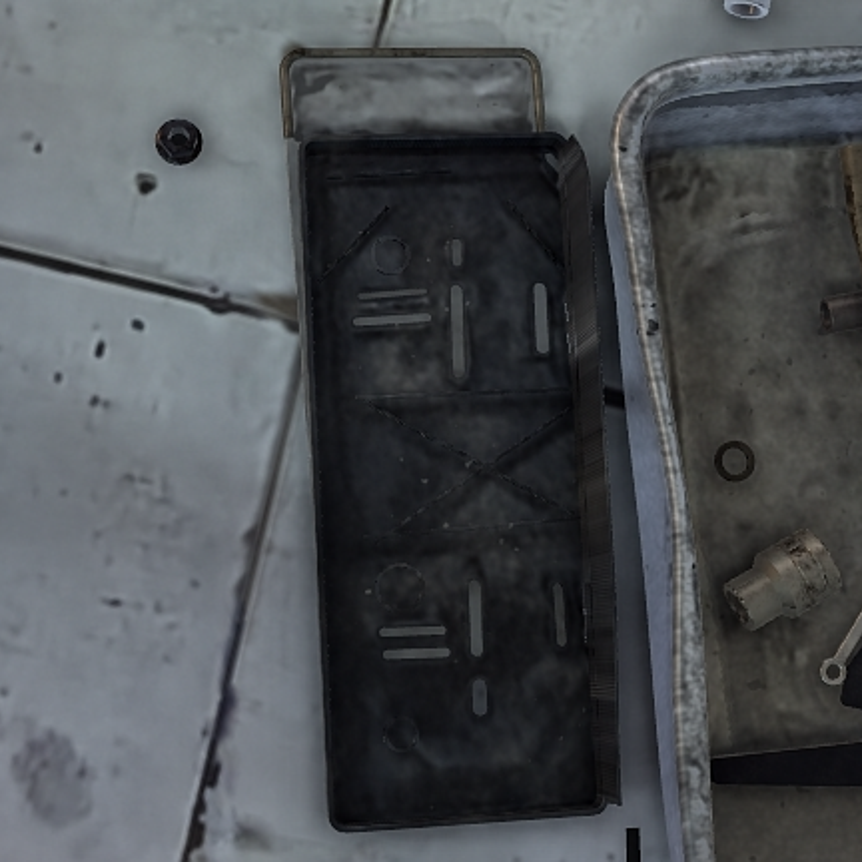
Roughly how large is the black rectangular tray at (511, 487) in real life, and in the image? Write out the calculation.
True span ≈ 29.4 cm
Edges: (445, 133), (476, 823)
Span in the image = √((476 − 445)² + (823 − 133)²) = 691 px
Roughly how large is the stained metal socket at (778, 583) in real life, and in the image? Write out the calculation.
True span ≈ 4.9 cm
Edges: (732, 611), (829, 554)
Span in the image = √((829 − 732)² + (611 − 554)²) = 113 px
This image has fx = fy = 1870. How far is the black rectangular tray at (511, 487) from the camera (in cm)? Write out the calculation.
Distance = focal length × true span ÷ span in the image = 1870 × 29.4 ÷ 691 = 79.6 cm
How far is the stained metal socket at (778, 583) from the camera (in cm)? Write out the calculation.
Distance = focal length × true span ÷ span in the image = 1870 × 4.9 ÷ 113 = 81.1 cm
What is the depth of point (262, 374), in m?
0.792
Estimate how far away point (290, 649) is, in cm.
78.0
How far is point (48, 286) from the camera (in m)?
0.783
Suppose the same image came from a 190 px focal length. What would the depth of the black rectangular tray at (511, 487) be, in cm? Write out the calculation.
Distance = focal length × true span ÷ span in the image = 190 × 29.4 ÷ 691 = 8.1 cm
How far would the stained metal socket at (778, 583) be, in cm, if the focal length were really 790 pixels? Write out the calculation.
Distance = focal length × true span ÷ span in the image = 790 × 4.9 ÷ 113 = 34.3 cm
